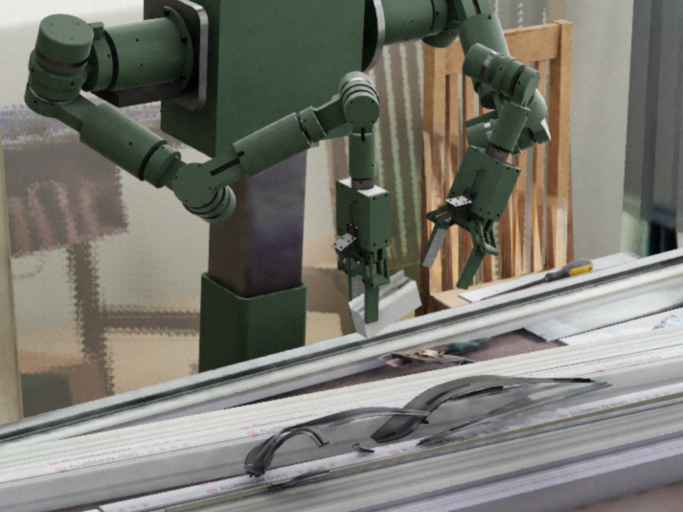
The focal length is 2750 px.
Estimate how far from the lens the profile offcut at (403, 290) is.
4.46 m.
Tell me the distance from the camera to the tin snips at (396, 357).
4.60 m.
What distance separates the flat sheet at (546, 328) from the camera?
4.81 m.
